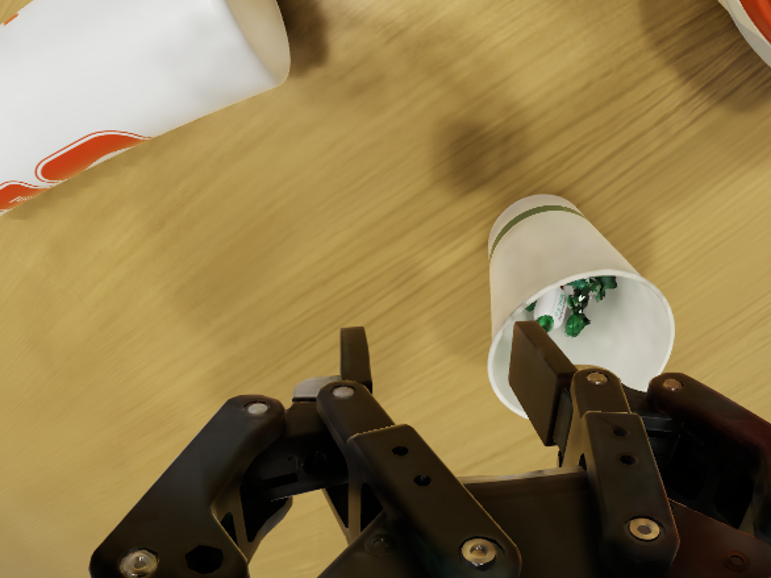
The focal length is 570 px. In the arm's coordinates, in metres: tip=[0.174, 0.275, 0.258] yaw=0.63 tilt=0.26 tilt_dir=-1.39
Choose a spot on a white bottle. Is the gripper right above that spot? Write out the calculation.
White bottle: at (132, 63)
Going straight down, the gripper lands at: (419, 163)
Offset right in the image ≈ -0.116 m
Offset up in the image ≈ 0.075 m
Image right, in the arm's axes = (cos(yaw), sin(yaw)) = (cos(0.63), sin(0.63)) = (0.808, 0.589)
Image up, in the arm's axes = (-sin(yaw), cos(yaw)) = (-0.589, 0.808)
Move = offset right × image right + offset up × image up = -0.116 × (0.808, 0.589) + 0.075 × (-0.589, 0.808) = (-0.138, -0.008) m
New position = tip + move = (0.174, 0.275) + (-0.138, -0.008) = (0.036, 0.267) m
Length of the move = √((-0.138)² + (-0.008)²) = 0.138 m
Lined up (within 0.02 m)? 0.138 ≥ 0.02, so no
